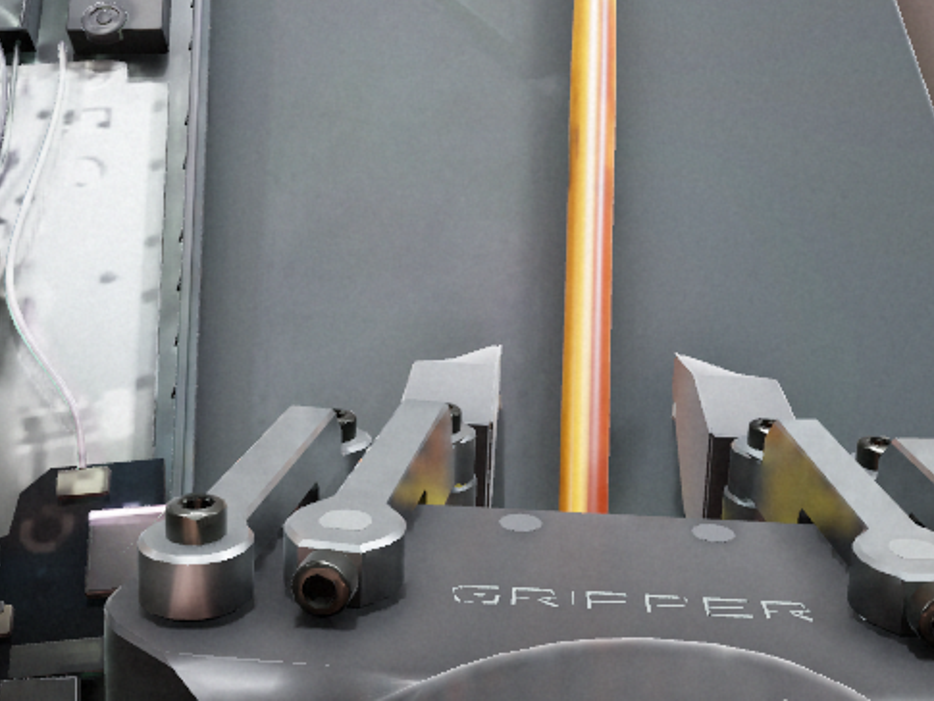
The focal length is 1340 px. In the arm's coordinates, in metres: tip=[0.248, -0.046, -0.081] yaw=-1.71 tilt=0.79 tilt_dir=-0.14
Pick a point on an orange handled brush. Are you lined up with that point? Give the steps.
Orange handled brush: at (588, 280)
Spot straight below the gripper: (581, 381)
Offset right in the image ≈ 0.000 m
Offset up in the image ≈ 0.016 m
Image right, in the arm's axes = (cos(yaw), sin(yaw)) = (cos(-1.71), sin(-1.71)) = (-0.139, -0.990)
Image up, in the arm's axes = (-sin(yaw), cos(yaw)) = (0.990, -0.139)
Move = offset right × image right + offset up × image up = 0.000 × (-0.139, -0.990) + 0.016 × (0.990, -0.139) = (0.016, -0.002) m
Goal = tip + move = (0.248, -0.046) + (0.016, -0.002) = (0.264, -0.048) m
Length of the move = √(0.016² + (-0.002)²) = 0.016 m
Lined up (within 0.02 m)? 0.016 < 0.02, so yes
